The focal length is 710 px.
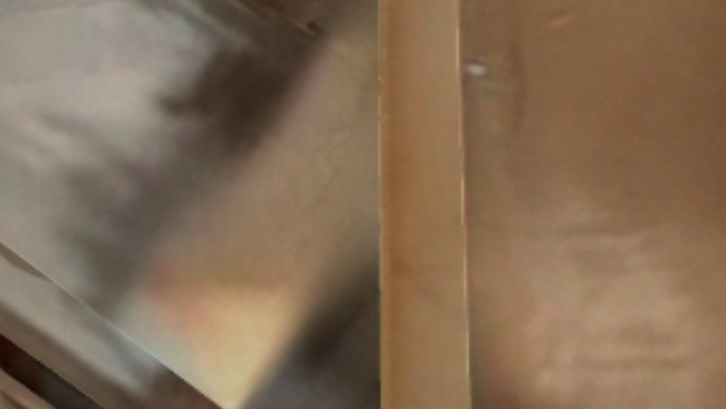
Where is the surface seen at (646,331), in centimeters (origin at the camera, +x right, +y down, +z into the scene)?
(5.9, 2.7, 14.5)

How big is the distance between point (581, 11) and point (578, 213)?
0.162 ft

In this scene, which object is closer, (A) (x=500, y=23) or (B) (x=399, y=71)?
(B) (x=399, y=71)

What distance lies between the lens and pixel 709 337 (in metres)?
0.144

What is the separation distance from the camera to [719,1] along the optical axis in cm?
16.6

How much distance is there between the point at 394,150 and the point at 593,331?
0.062 metres

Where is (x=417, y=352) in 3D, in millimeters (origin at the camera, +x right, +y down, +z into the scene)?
(8, 22, 107)

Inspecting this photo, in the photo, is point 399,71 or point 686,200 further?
point 686,200

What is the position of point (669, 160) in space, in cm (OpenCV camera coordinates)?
(6.8, -1.0, 15.5)

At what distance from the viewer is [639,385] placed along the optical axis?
0.141 meters

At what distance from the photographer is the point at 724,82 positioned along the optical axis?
0.526 feet

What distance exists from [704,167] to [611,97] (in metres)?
0.026

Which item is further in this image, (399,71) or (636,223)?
(636,223)

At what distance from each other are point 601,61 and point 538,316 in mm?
61

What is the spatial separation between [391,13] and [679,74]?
0.077m

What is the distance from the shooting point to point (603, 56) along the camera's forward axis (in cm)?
16.3

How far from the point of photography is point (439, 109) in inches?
4.66

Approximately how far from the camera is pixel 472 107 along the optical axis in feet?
0.527

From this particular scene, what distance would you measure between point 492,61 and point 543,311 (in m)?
0.058

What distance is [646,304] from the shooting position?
0.480 ft

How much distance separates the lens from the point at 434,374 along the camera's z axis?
0.106m
